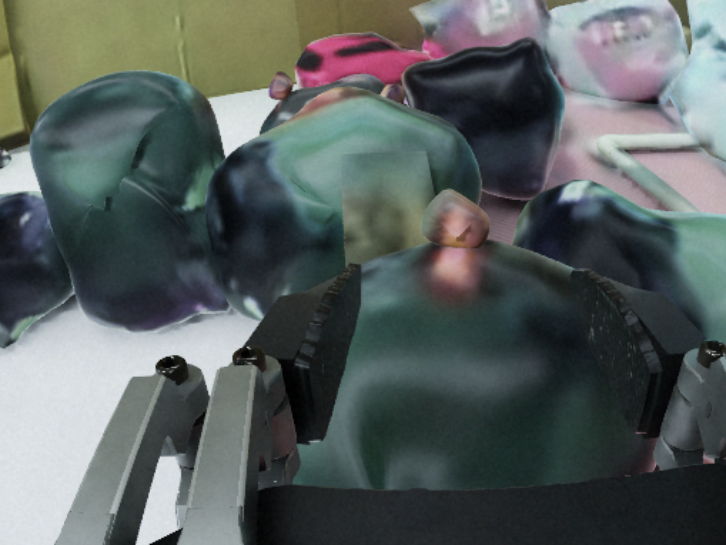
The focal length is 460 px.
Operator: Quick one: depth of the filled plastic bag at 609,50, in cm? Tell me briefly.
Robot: The depth is 67.9 cm.
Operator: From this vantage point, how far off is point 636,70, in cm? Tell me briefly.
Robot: About 66.9 cm from the camera.
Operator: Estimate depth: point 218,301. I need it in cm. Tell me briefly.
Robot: About 32.1 cm.
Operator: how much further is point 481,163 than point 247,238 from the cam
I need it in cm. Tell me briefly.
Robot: by 9.0 cm
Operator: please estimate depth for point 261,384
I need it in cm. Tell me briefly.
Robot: Looks like 6.3 cm.
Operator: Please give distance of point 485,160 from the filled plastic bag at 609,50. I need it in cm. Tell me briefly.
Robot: Just about 55.0 cm.
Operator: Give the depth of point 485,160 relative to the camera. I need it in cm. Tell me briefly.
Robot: It's about 37.1 cm away.
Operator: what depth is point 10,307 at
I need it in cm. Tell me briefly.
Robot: The camera is 32.1 cm from point 10,307.
